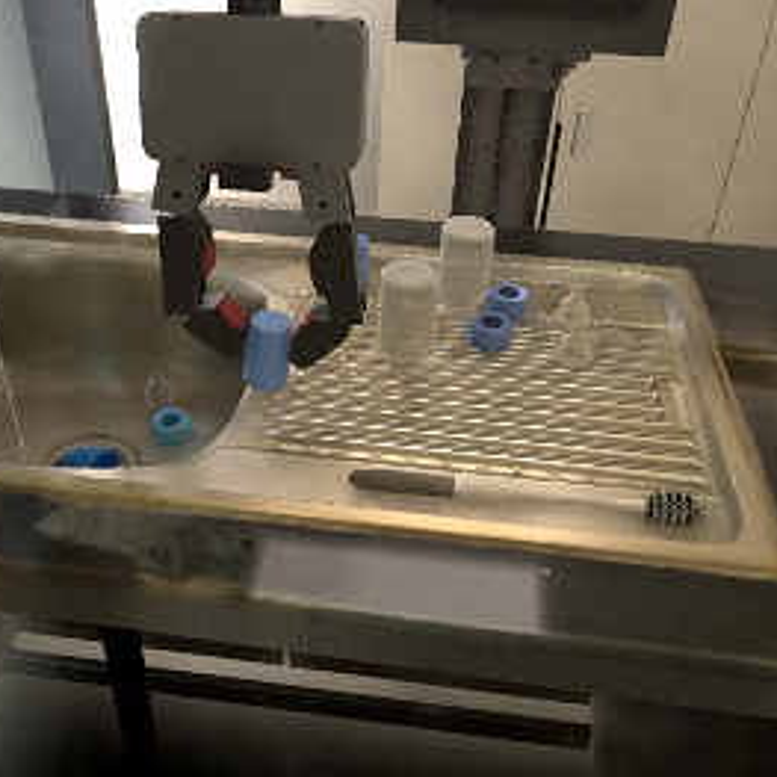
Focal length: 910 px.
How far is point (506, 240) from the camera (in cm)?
109.2
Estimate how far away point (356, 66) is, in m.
0.684
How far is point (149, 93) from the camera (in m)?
0.712
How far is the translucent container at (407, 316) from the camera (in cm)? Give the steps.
Actual span ≈ 11.1 cm
Edges: (407, 260), (407, 372)
Span in pixels = 372 - 260 = 112 px
Depth = focal length × actual span / span in pixels = 910 × 11.1 / 112 = 90.2 cm
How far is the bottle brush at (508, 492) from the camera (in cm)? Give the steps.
Actual span ≈ 28.7 cm
Edges: (349, 476), (705, 512)
Span in pixels = √((705 - 349)² + (512 - 476)²) = 358 px
Depth = focal length × actual span / span in pixels = 910 × 28.7 / 358 = 73.0 cm
